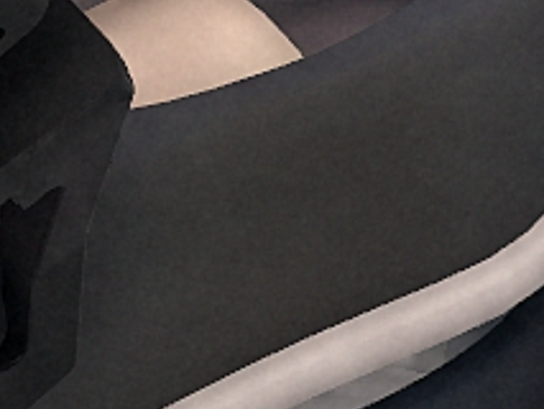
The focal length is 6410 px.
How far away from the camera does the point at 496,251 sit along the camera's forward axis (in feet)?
3.016

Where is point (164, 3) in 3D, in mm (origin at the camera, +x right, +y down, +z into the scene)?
(-15, -29, 914)

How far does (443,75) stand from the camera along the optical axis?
35.06 inches

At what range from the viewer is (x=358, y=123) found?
0.885 meters

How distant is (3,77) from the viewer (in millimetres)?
806

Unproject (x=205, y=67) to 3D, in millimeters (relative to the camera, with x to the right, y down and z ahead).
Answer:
(-9, -19, 900)

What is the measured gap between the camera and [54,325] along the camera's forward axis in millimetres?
855

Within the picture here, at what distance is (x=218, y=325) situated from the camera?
2.922ft

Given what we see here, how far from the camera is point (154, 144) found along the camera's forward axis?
86.4 cm

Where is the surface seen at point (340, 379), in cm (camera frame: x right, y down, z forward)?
(1.0, 2.5, 90.9)

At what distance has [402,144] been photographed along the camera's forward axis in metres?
0.893

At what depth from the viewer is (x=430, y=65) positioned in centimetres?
88.8
